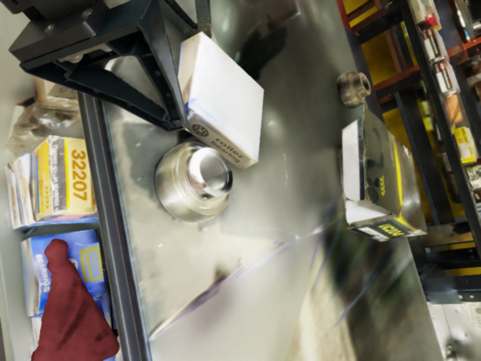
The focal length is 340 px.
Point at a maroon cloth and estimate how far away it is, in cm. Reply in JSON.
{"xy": [86, 338], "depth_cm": 32.3}
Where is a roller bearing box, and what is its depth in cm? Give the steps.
Location: (230, 106)
Edge pixels: (178, 65), (259, 142)
Apparent size = sqrt((259 - 178)**2 + (142 - 65)**2) = 112 px
True size ~ 7.8 cm
Depth = focal length * true size / apparent size = 340 * 7.8 / 112 = 23.7 cm
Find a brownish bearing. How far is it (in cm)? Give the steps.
Location: (353, 98)
Edge pixels: (347, 71), (360, 105)
Apparent size = sqrt((360 - 347)**2 + (105 - 71)**2) = 36 px
True size ~ 4.6 cm
Depth = focal length * true size / apparent size = 340 * 4.6 / 36 = 43.4 cm
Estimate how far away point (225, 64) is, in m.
0.245
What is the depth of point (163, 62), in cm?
15.0
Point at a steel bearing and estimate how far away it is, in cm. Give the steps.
Location: (191, 186)
Edge pixels: (194, 142), (194, 222)
Apparent size = 222 - 142 = 80 px
True size ~ 4.8 cm
Depth = focal length * true size / apparent size = 340 * 4.8 / 80 = 20.4 cm
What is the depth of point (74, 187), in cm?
30.7
